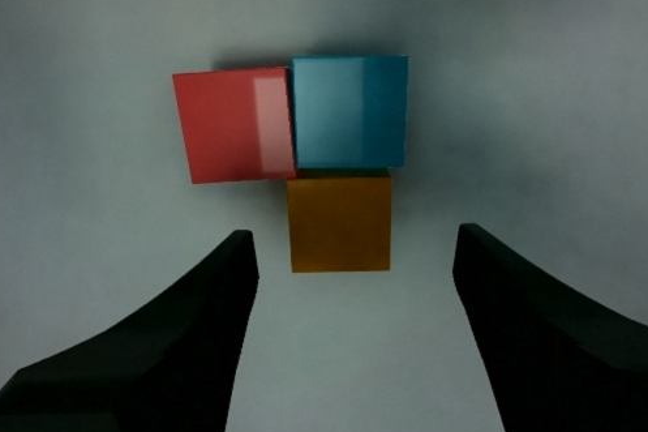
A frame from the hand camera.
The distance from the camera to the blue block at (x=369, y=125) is 12.9 centimetres.
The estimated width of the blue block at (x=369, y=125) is 4.0 centimetres.
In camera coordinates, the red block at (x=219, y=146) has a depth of 13.1 centimetres.
